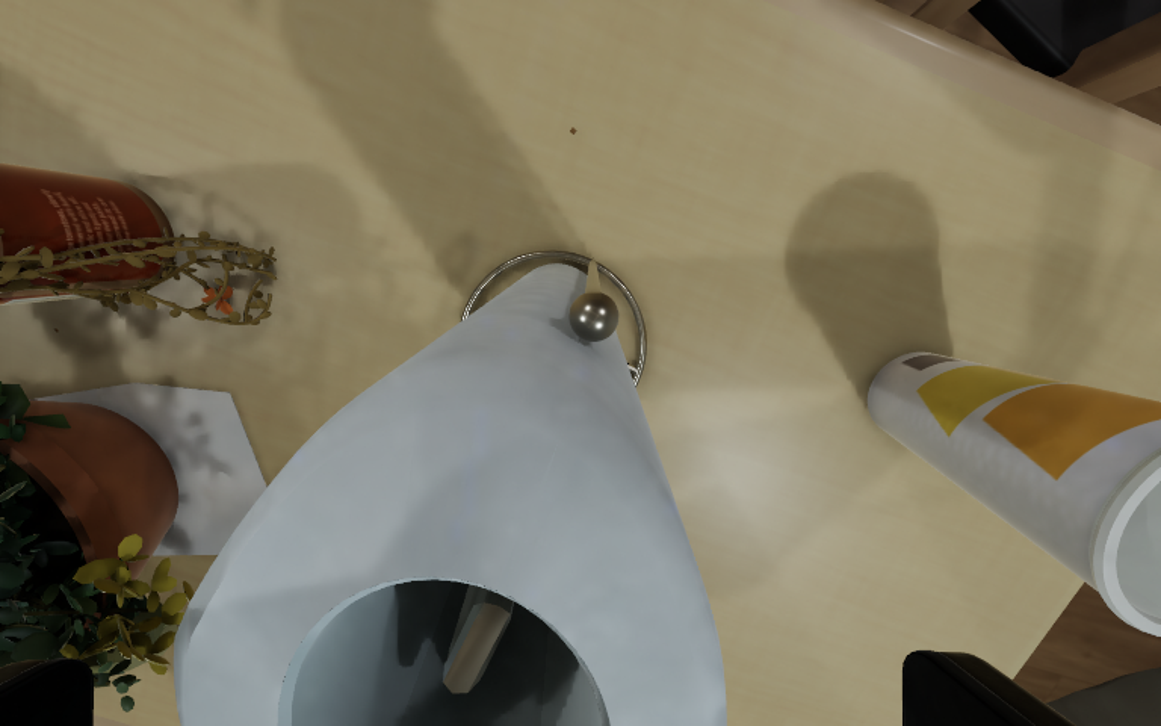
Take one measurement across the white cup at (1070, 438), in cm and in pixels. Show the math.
Real span ≈ 7.3 cm
Endpoints: (1005, 522), (1109, 390)
Span in the image = sqrt((1109 - 1005)^2 + (522 - 390)^2) = 168 px
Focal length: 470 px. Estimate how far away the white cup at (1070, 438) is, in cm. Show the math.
Depth = focal length * real span / span in the image = 470 * 7.3 / 168 = 20.4 cm
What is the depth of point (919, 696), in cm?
4.6
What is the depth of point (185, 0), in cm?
28.7
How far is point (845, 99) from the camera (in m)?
0.294
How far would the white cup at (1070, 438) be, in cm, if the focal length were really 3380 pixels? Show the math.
Depth = focal length * real span / span in the image = 3380 * 7.3 / 168 = 146.9 cm
